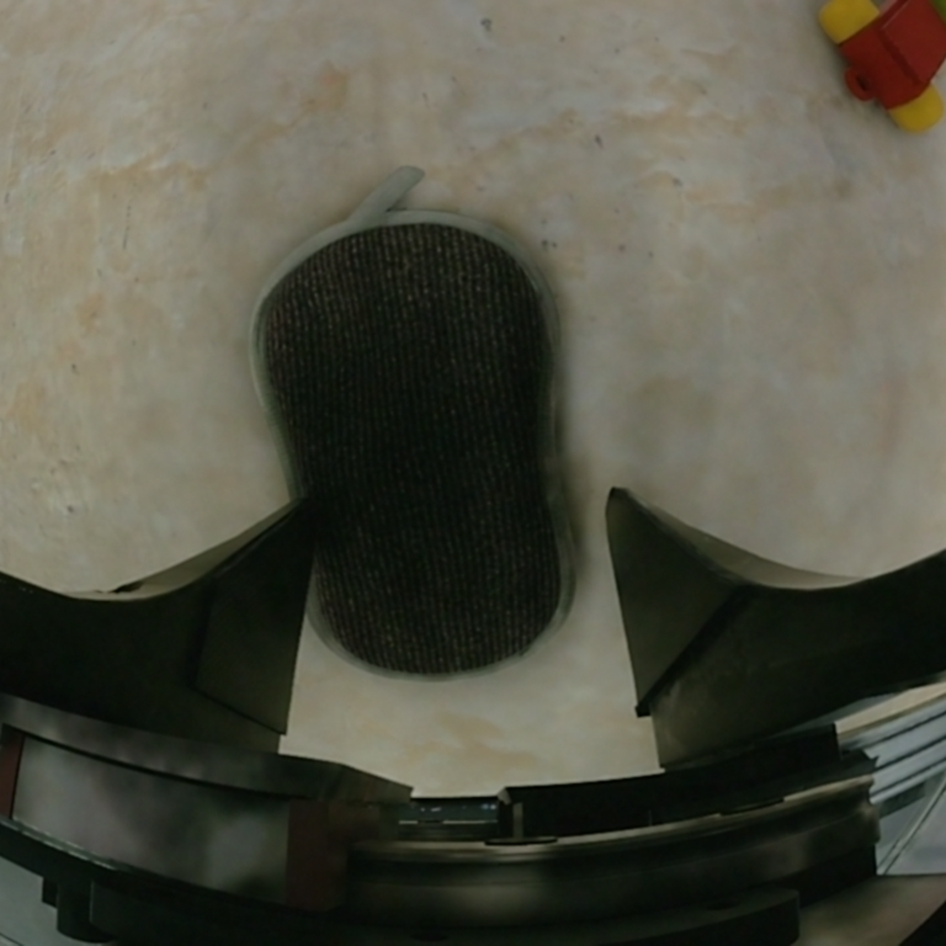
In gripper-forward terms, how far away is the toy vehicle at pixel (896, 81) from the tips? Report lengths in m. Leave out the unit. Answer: 0.106
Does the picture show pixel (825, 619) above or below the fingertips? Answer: Below.
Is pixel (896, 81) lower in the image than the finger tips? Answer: Nope.
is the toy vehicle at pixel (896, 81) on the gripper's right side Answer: Yep.
